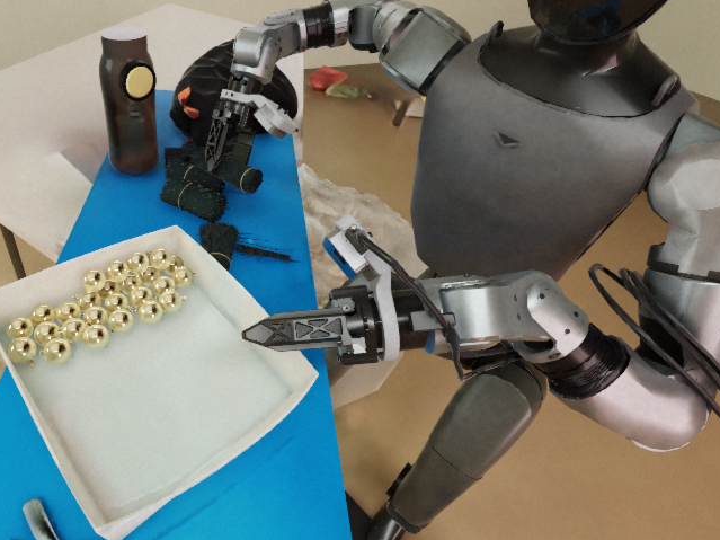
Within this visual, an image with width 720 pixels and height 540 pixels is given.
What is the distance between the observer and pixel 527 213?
0.508 metres

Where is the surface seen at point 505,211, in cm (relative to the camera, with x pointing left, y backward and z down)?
(-12.8, -51.9, -6.1)

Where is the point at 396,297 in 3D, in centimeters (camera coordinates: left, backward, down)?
(-1.9, -39.2, 2.0)

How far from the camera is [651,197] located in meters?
0.454

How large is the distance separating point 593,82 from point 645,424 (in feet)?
0.917

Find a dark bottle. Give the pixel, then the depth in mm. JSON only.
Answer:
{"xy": [132, 59], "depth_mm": 675}

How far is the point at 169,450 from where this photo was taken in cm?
45.3

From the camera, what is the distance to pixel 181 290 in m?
0.620

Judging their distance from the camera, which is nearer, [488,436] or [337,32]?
[337,32]

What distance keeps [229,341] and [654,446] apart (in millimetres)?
415

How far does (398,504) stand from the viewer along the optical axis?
882mm

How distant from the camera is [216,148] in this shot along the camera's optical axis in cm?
60.8

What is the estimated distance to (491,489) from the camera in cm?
137.6

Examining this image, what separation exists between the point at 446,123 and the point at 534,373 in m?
0.404

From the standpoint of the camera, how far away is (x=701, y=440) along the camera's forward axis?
1709 millimetres

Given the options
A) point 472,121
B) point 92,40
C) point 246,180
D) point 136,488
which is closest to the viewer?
point 136,488

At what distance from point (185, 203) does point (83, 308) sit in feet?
0.896

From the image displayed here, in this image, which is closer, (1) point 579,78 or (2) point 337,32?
(1) point 579,78
